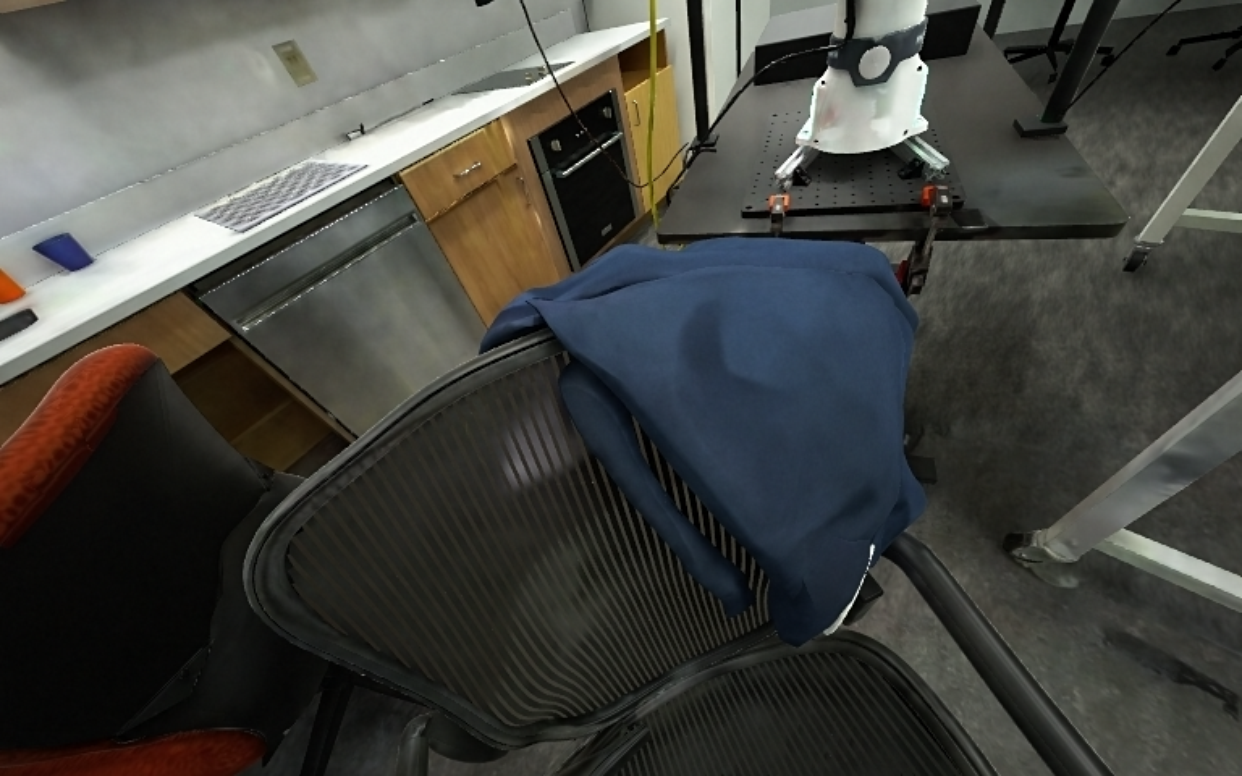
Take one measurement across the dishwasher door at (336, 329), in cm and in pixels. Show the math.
True span ≈ 59.7 cm
Edge pixels: (274, 366), (449, 264)
Apparent span = √((449 - 274)² + (366 - 264)²) = 203 px
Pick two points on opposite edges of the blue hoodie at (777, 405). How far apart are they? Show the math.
True span ≈ 37.2 cm
Edge pixels: (624, 244), (899, 534)
Apparent span = √((899 - 624)² + (534 - 244)²) = 400 px
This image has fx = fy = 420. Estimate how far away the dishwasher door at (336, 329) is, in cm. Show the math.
Distance from the camera = focal length · true span / apparent span = 420 · 59.7 / 203 = 123.5 cm
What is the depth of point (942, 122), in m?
0.775
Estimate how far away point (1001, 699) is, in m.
0.345
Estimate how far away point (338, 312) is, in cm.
123.1
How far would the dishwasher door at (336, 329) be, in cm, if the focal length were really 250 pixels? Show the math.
Distance from the camera = focal length · true span / apparent span = 250 · 59.7 / 203 = 73.5 cm
